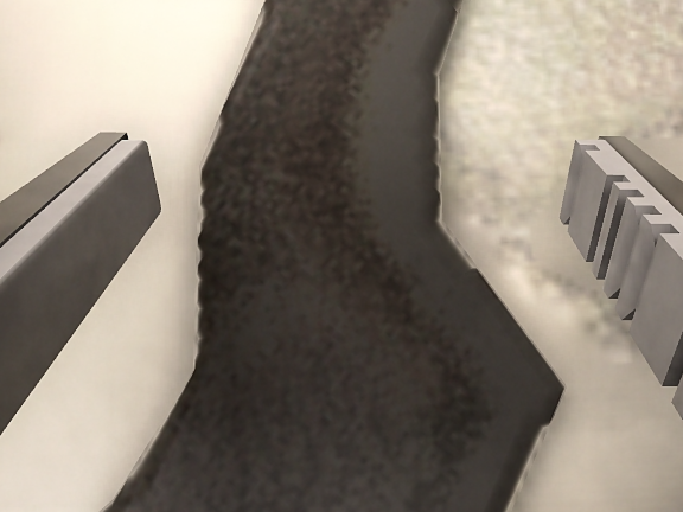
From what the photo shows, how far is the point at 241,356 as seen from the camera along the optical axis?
0.297ft

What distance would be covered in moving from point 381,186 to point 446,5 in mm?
35

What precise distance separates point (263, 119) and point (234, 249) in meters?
0.023

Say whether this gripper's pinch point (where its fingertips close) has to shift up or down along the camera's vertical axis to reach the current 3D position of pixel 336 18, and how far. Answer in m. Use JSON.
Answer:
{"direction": "up", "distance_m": 0.031}

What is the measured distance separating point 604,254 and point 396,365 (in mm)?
38

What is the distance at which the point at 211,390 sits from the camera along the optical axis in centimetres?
9.0

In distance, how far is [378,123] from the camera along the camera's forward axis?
0.095 meters

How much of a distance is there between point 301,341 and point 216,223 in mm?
24

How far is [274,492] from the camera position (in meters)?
0.087

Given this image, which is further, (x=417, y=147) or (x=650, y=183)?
(x=417, y=147)

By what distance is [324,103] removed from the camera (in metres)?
0.096

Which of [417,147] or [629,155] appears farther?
[417,147]

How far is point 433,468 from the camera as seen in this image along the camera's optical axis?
0.086 metres

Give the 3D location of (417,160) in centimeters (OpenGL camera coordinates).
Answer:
(1.3, 1.6, -9.4)

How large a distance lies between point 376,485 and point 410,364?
1.9 cm

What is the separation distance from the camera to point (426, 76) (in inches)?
3.77

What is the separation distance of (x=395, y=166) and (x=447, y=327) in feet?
0.093

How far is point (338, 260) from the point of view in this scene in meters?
0.092

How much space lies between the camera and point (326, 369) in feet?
0.294

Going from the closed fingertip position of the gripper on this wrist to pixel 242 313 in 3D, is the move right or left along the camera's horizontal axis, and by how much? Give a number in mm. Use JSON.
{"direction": "left", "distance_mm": 19}

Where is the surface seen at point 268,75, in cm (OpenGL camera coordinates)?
(-1.3, 3.1, -9.7)

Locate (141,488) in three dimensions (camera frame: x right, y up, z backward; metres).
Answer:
(-0.031, -0.036, -0.088)

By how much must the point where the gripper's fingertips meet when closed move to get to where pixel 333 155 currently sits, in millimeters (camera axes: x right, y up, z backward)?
(-5, 6, -17)

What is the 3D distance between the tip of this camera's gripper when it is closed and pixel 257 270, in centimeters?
2.6
